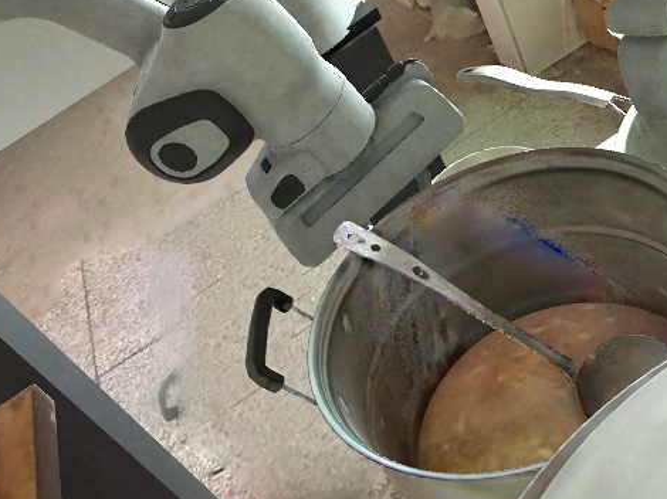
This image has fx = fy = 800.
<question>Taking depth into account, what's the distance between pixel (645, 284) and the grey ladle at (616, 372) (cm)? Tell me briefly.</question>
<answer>As the crow flies, pixel (645, 284) to the grey ladle at (616, 372) is 8.4 cm.</answer>
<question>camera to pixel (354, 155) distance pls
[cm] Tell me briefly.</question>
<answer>From the lens, pixel (354, 155) is about 66.9 cm away.</answer>
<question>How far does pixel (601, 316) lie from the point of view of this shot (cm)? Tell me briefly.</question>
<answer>In camera coordinates, pixel (601, 316) has a depth of 69.6 cm.</answer>
